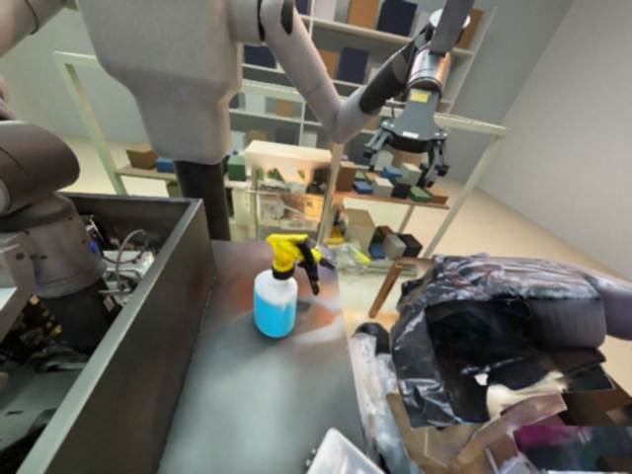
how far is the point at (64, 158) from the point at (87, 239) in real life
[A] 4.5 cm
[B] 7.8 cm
B
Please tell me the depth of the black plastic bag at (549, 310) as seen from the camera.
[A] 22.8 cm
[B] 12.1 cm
A
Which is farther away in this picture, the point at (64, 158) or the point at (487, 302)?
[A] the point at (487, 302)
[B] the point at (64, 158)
A
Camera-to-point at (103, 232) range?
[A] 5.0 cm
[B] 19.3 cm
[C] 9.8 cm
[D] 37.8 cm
D
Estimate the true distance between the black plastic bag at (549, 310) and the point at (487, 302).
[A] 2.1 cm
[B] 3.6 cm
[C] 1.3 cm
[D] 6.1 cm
D
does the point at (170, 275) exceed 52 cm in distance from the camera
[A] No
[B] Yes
A
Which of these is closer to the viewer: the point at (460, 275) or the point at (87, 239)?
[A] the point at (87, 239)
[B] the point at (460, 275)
A
